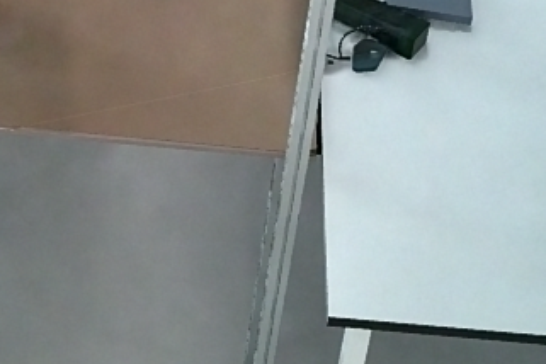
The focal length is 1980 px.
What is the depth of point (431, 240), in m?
3.602
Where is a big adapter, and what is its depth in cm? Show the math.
Location: (407, 26)
Edges: (371, 39), (388, 5)
Apparent span = sqrt((388 - 371)^2 + (39 - 5)^2) = 38 px
Real span: about 7.9 cm
Distance from the camera = focal length * real span / apparent span = 1980 * 7.9 / 38 = 411.6 cm
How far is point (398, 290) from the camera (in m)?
3.501
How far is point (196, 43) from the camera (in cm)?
400.2
